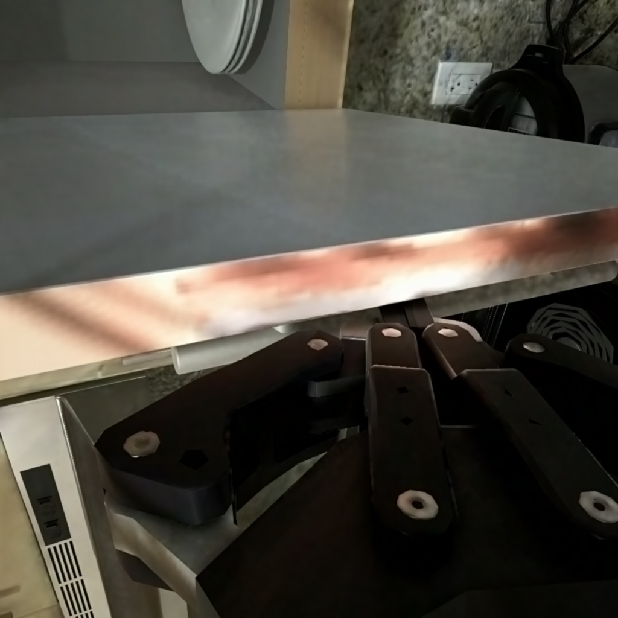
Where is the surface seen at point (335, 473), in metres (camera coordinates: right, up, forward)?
(0.004, -0.027, 0.088)

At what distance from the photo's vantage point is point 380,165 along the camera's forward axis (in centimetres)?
23.4

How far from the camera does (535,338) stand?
12.6cm

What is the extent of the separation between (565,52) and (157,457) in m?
1.110

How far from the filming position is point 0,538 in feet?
2.108

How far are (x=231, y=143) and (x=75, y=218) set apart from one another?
0.161 m

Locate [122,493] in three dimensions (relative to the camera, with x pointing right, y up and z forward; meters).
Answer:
(-0.030, -0.029, 0.084)

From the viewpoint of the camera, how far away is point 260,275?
0.123 meters

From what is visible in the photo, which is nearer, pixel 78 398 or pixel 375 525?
pixel 375 525

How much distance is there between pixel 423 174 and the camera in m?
0.215

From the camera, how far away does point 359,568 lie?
70 millimetres

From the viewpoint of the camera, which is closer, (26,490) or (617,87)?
(26,490)

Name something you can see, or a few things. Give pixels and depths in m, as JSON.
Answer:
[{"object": "black power cord", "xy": [612, 26], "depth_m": 0.840}]

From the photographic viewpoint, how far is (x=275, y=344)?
0.391ft

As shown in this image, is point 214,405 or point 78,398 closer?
point 214,405

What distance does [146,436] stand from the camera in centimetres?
8.8

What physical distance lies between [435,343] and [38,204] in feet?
0.419

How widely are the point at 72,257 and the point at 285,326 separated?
7.6cm
